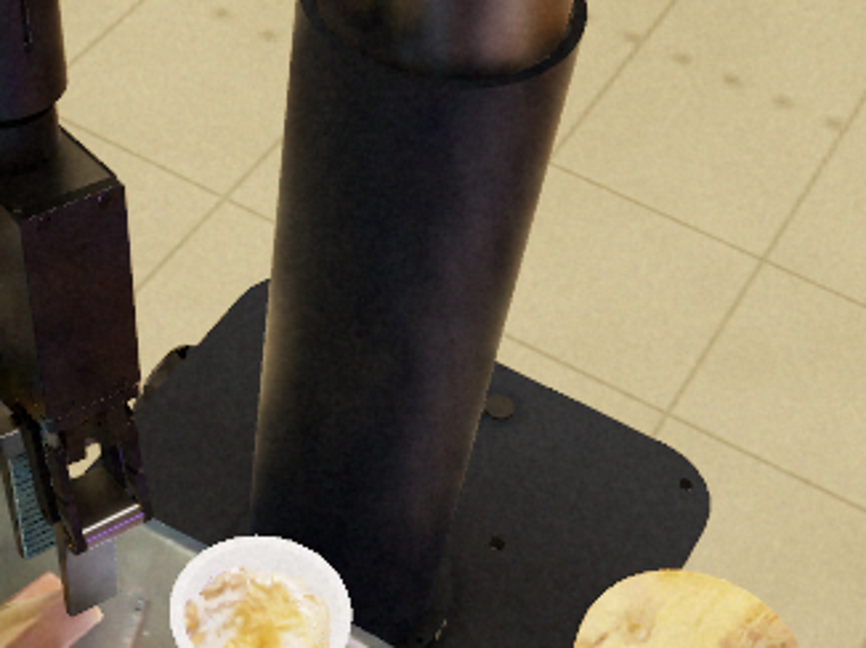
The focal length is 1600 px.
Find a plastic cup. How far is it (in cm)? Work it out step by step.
Pixel: (240, 590)
Opposite edges: (178, 642), (344, 642)
Size in the image = 344 - 178 = 166 px
True size ≈ 6.8 cm
Depth = focal length * true size / size in the image = 1600 * 6.8 / 166 = 65.5 cm
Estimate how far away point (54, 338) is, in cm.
55.4
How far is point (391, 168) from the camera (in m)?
0.859
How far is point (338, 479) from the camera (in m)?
1.086
